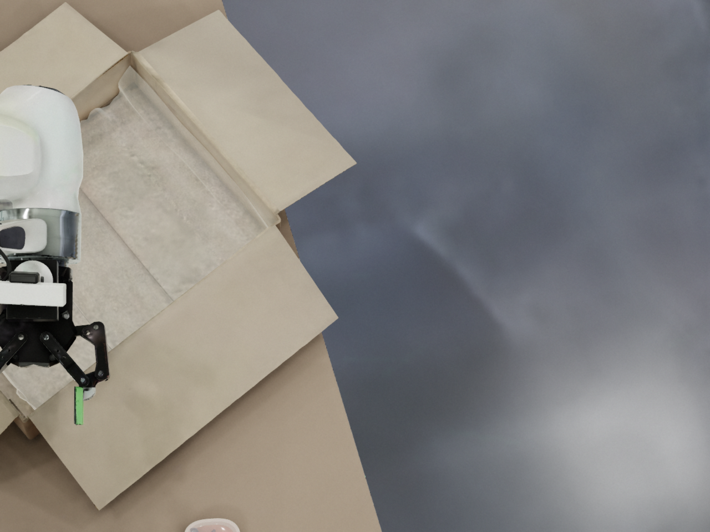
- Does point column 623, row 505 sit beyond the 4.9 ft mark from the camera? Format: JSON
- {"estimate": true}
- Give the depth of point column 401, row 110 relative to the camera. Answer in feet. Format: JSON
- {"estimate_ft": 11.6}
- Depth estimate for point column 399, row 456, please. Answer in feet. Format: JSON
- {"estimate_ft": 11.1}
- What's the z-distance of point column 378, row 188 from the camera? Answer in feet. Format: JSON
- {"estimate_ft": 11.5}
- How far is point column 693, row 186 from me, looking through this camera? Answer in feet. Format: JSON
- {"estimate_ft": 11.6}
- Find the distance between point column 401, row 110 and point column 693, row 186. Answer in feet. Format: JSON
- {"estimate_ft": 1.6}
